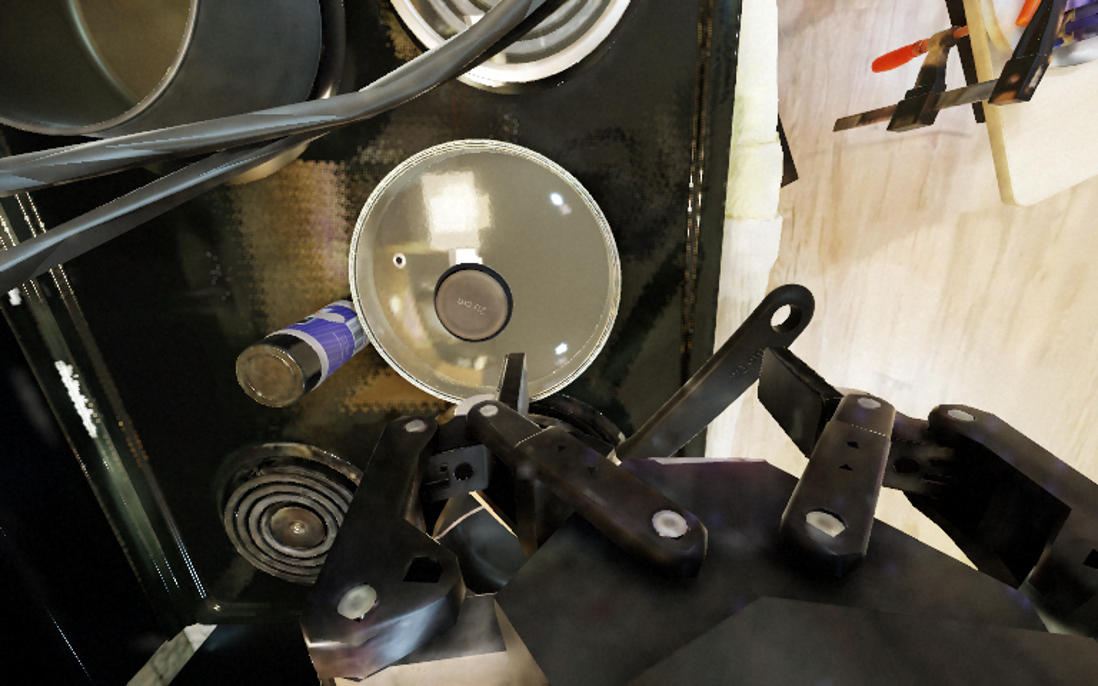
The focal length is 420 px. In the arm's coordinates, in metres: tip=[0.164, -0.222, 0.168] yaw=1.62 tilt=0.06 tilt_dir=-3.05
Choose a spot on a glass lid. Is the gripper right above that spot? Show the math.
Glass lid: pixel (521, 282)
Spot straight below the gripper: (599, 281)
Gap right in the image ≈ -0.058 m
Gap up in the image ≈ 0.005 m
Image right, in the arm's axes = (cos(yaw), sin(yaw)) = (cos(1.62), sin(1.62)) = (-0.049, 0.999)
Image up, in the arm's axes = (-sin(yaw), cos(yaw)) = (-0.999, -0.049)
Move = gap right × image right + gap up × image up = -0.058 × (-0.049, 0.999) + 0.005 × (-0.999, -0.049) = (-0.002, -0.058) m
Goal = tip + move = (0.164, -0.222) + (-0.002, -0.058) = (0.162, -0.280) m
Distance to move = √((-0.002)² + (-0.058)²) = 0.058 m
Lined up (within 0.02 m)? 0.058 ≥ 0.02, so no
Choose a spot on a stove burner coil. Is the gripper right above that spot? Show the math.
Stove burner coil: pixel (310, 513)
Spot straight below the gripper: (599, 281)
Gap right in the image ≈ -0.286 m
Gap up in the image ≈ -0.232 m
Image right, in the arm's axes = (cos(yaw), sin(yaw)) = (cos(1.62), sin(1.62)) = (-0.049, 0.999)
Image up, in the arm's axes = (-sin(yaw), cos(yaw)) = (-0.999, -0.049)
Move = gap right × image right + gap up × image up = -0.286 × (-0.049, 0.999) + (-0.232) × (-0.999, -0.049) = (0.246, -0.274) m
Goal = tip + move = (0.164, -0.222) + (0.246, -0.274) = (0.410, -0.496) m
Distance to move = √(0.246² + (-0.274)²) = 0.368 m
Lined up (within 0.02 m)? 0.368 ≥ 0.02, so no
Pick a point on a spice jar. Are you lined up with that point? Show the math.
Spice jar: pixel (342, 332)
Spot straight below the gripper: (599, 281)
Gap right in the image ≈ -0.194 m
Gap up in the image ≈ -0.030 m
Image right, in the arm's axes = (cos(yaw), sin(yaw)) = (cos(1.62), sin(1.62)) = (-0.049, 0.999)
Image up, in the arm's axes = (-sin(yaw), cos(yaw)) = (-0.999, -0.049)
Move = gap right × image right + gap up × image up = -0.194 × (-0.049, 0.999) + (-0.030) × (-0.999, -0.049) = (0.039, -0.192) m
Goal = tip + move = (0.164, -0.222) + (0.039, -0.192) = (0.203, -0.414) m
Distance to move = √(0.039² + (-0.192)²) = 0.196 m
Lined up (within 0.02 m)? 0.196 ≥ 0.02, so no
